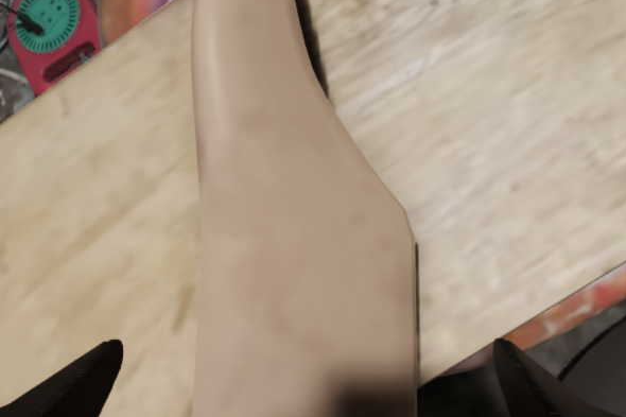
1. Is the spot at pixel (543, 156) on the gripper's right or left side? Use a full sentence.
With respect to the fingers, the spot at pixel (543, 156) is located on the right.
2. how much do i slide the jaws over and up or down so they're lined up on the spot at pixel (248, 150)
Use a full sentence.
Lining up the fingers on the spot at pixel (248, 150) means moving them 0.016 m to the left and 0.043 m up.
3. What lateral offset separates the spot at pixel (108, 315) from the gripper's fingertips? Use a full sentence.
The horizontal offset in the image from the tool tip to the spot at pixel (108, 315) is 0.079 m to the left.
4. What is the remaining forward travel for the fingers to reach the spot at pixel (543, 156)? Use a full sentence.
Moving straight along its axis, the tool tip reaches the level of the spot at pixel (543, 156) after 0.049 m.
5. Compute the distance along the gripper's forward axis from the finger tips to the spot at pixel (248, 150). Use a full sentence.
Depth-wise, along the approach, the spot at pixel (248, 150) lies in front of the fingers by 0.013 m.
6. Should the arm shift up or down, in the image from its camera, to be aimed at the spot at pixel (543, 156)? Use a full sentence.
Seen from the hand camera, aiming at the spot at pixel (543, 156) calls for a shift up.
